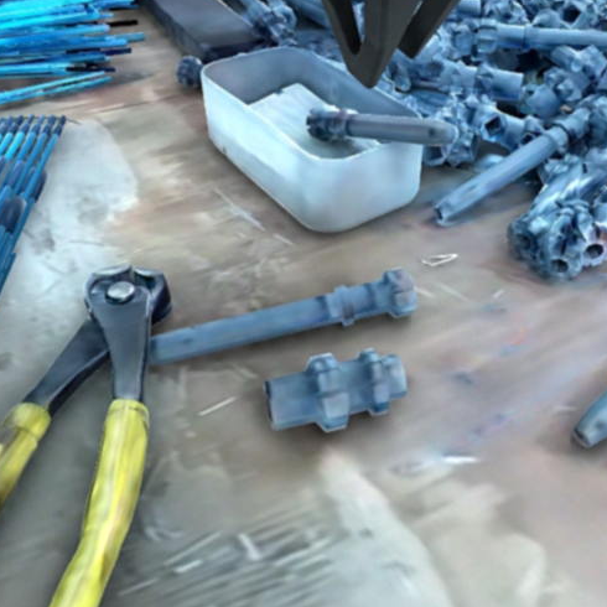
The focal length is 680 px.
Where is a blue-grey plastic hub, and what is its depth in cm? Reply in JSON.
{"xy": [384, 380], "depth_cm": 20.7}
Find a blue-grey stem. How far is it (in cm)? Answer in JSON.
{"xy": [390, 128], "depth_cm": 27.5}
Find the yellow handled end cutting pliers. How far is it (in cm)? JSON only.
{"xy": [119, 297], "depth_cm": 23.8}
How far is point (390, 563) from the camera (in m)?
0.180
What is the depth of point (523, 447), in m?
0.210
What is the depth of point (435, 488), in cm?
19.8
